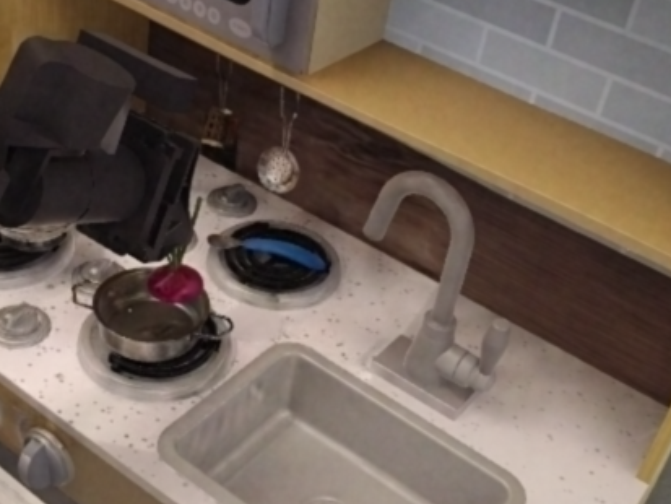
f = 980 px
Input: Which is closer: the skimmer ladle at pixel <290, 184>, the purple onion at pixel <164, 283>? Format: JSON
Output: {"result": "purple onion"}
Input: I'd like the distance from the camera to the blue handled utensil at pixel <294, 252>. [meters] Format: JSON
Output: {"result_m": 0.956}
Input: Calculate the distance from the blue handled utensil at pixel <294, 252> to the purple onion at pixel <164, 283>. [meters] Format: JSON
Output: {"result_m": 0.176}
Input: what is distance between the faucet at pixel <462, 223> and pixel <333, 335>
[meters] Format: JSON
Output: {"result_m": 0.200}
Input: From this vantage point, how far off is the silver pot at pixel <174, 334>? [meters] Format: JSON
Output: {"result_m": 0.858}
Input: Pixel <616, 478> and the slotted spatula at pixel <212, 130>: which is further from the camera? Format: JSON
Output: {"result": "slotted spatula at pixel <212, 130>"}
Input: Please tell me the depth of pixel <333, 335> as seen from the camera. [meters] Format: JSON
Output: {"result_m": 0.918}
